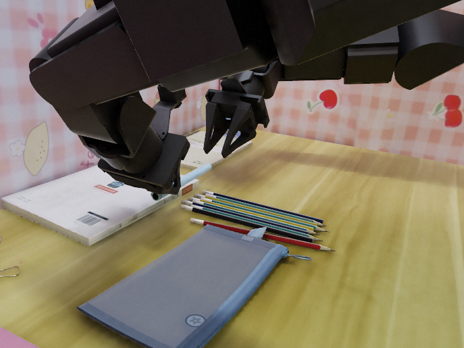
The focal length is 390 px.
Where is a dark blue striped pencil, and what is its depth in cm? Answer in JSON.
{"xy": [317, 220], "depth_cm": 54.8}
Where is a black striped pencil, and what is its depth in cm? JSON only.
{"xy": [250, 224], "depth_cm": 52.6}
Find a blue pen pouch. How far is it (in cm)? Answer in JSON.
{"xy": [207, 278], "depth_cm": 40.3}
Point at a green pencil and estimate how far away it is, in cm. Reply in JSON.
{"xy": [314, 226], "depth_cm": 52.7}
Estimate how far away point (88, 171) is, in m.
0.65
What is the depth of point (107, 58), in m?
0.27
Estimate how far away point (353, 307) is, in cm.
38.5
